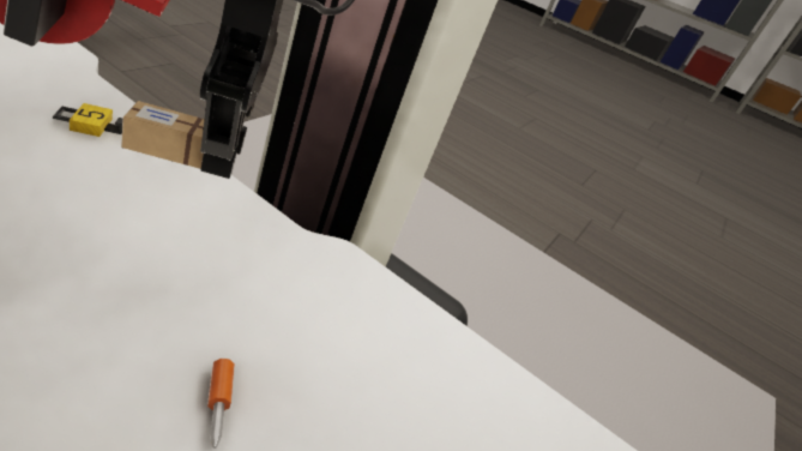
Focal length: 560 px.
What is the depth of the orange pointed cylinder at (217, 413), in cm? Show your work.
True span ~ 5.3 cm
Opposite edges: (213, 448), (224, 358)
Span in the image = sqrt((224 - 213)**2 + (448 - 358)**2) = 91 px
Distance = focal length * true span / span in the image = 560 * 5.3 / 91 = 32.6 cm
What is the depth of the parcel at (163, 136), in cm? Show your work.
True span ~ 3.0 cm
Opposite edges: (158, 157), (170, 110)
Span in the image = sqrt((170 - 158)**2 + (157 - 110)**2) = 49 px
Distance = focal length * true span / span in the image = 560 * 3.0 / 49 = 34.3 cm
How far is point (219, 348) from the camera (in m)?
0.367
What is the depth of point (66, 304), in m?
0.363
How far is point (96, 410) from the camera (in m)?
0.311
